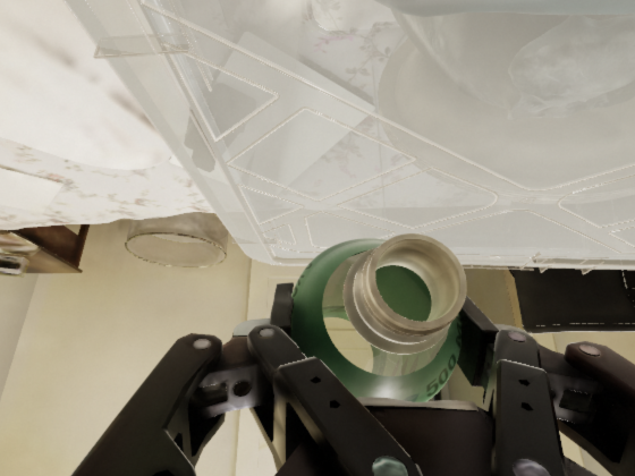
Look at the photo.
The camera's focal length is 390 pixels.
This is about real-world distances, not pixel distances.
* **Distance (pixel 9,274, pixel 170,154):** 1.607 m
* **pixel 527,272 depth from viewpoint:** 0.455 m
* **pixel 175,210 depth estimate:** 0.808 m
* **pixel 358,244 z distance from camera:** 0.147 m
